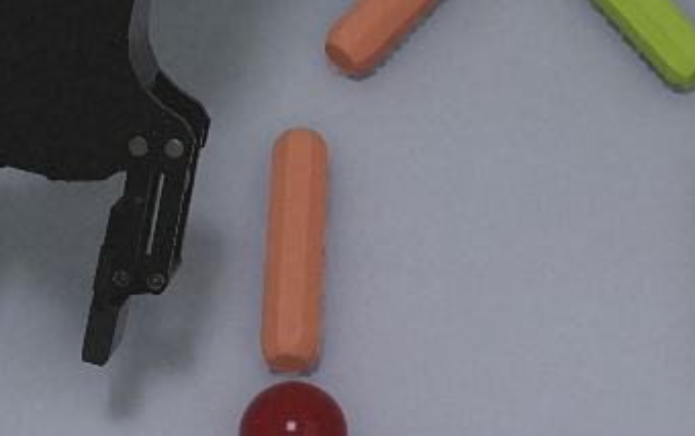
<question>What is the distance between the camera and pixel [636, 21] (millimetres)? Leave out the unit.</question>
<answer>657</answer>
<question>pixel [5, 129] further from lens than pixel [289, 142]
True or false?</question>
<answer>false</answer>
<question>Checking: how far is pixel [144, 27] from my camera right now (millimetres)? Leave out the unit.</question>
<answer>538</answer>
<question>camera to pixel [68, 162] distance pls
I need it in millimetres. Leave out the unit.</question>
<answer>532</answer>
